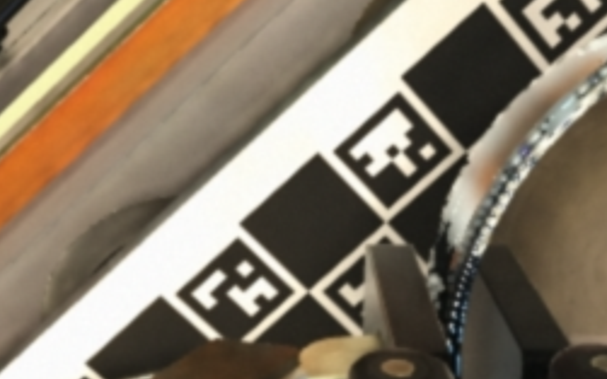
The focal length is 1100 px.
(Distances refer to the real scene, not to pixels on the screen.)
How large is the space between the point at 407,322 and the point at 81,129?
12.2cm

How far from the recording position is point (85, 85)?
0.239 metres

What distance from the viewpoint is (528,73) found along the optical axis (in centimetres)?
20.3

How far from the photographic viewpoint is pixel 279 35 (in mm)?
226

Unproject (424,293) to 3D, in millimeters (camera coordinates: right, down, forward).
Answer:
(16, 14, 149)

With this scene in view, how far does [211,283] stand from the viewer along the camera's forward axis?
207 mm

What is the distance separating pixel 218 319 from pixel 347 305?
0.025 metres

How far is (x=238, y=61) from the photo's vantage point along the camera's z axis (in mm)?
226

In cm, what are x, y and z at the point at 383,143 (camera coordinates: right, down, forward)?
(1.5, -0.8, 20.3)

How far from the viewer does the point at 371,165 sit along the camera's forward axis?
20.4 centimetres

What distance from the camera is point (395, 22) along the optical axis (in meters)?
0.196

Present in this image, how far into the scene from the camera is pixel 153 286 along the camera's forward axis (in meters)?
0.205

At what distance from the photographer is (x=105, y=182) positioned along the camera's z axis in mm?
230

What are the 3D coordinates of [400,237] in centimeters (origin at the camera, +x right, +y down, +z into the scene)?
(1.8, 0.9, 21.0)
